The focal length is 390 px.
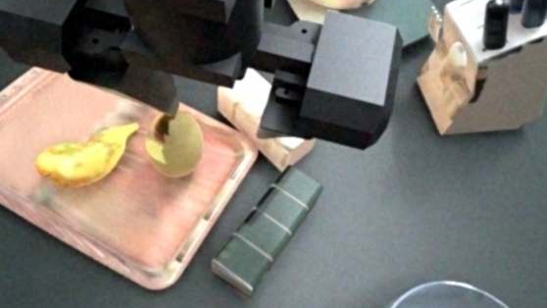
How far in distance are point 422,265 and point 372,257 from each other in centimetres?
4.2

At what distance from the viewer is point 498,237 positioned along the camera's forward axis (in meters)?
0.341

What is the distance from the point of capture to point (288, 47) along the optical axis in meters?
0.178

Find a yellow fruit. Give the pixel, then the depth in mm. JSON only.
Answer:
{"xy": [178, 138], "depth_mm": 281}

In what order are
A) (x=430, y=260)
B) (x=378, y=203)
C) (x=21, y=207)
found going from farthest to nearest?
(x=378, y=203), (x=430, y=260), (x=21, y=207)

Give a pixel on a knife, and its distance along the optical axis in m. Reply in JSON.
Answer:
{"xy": [528, 20], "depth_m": 0.285}

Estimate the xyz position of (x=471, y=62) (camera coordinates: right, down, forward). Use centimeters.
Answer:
(16.5, -7.6, 31.9)

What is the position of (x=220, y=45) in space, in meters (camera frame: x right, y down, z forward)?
(-0.021, -0.042, 0.152)

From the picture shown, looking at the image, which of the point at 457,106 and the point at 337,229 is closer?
the point at 337,229

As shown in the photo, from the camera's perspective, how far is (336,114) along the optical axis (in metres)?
0.165

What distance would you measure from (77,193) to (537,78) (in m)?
0.400

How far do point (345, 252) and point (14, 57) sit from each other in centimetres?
25.7

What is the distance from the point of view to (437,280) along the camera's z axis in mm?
314

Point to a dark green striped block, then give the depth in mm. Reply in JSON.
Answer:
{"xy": [280, 222], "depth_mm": 283}

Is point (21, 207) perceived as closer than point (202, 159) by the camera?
Yes

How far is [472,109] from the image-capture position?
35.7cm

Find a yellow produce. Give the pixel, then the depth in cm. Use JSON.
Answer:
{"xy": [77, 159], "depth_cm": 29.1}

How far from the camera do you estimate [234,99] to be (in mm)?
339

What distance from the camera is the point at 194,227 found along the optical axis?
1.000 ft

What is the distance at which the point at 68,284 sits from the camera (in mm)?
278

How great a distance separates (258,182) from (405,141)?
157 millimetres
